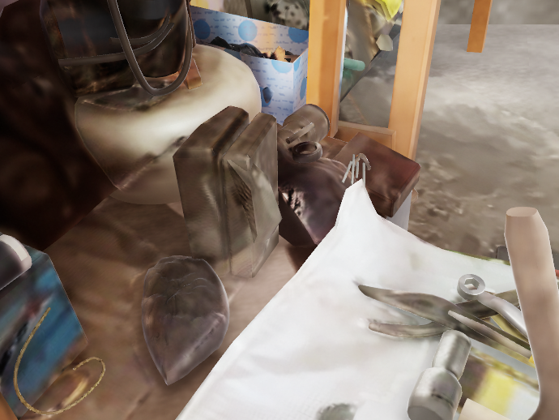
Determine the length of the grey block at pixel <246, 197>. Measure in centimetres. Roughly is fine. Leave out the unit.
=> 20
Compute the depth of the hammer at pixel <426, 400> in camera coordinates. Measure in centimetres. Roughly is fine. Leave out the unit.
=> 33
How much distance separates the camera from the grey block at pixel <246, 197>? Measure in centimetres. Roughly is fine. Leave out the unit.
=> 53
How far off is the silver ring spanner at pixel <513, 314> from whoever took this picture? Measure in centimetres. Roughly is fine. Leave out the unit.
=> 37
